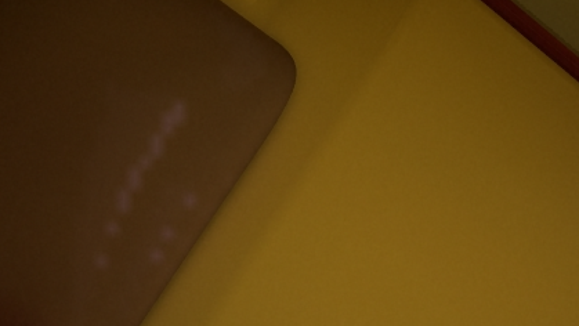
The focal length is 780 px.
Distance, the surface at (261, 73) to the surface at (412, 270)? (Unit: cm)
34.6 cm
Which is nearer in depth, the surface at (293, 141) or the surface at (0, 187)?
The surface at (0, 187)
What's the distance from my viewpoint to the surface at (261, 73)? (Unit: cm)
109.5 cm
depth from camera for the surface at (502, 199)
(Unit: cm)
118.9 cm
is the surface at (507, 270) further away than 53 cm from cam
Yes
Depth reading at the surface at (412, 270)? (Unit: cm)
109.8 cm
How far from the camera would you say the surface at (371, 242) is? (Unit: cm)
108.5 cm
Q: distance between the surface at (0, 187) and the surface at (293, 141)? (Unit: cm)
40.2 cm
